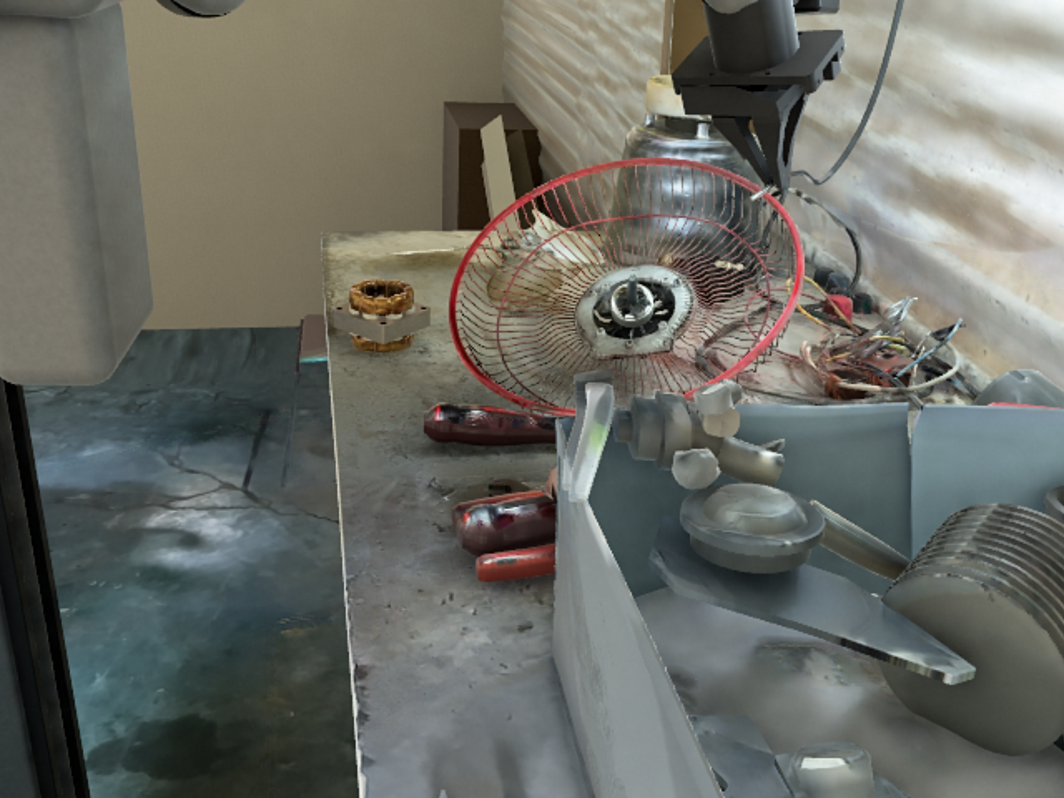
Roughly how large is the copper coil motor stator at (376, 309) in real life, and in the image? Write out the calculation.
Real size ≈ 7.1 cm
Edges: (352, 285), (412, 345)
Size in pixels = √((412 − 352)² + (345 − 285)²) = 85 px
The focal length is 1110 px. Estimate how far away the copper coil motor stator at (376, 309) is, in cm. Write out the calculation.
Distance from the camera = focal length × real size ÷ size in pixels = 1110 × 7.1 ÷ 85 = 92.7 cm
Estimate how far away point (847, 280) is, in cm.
112.5
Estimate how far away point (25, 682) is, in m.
1.026
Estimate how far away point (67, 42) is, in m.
0.766
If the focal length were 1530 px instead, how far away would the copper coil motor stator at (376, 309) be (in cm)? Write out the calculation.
Distance from the camera = focal length × real size ÷ size in pixels = 1530 × 7.1 ÷ 85 = 127.8 cm
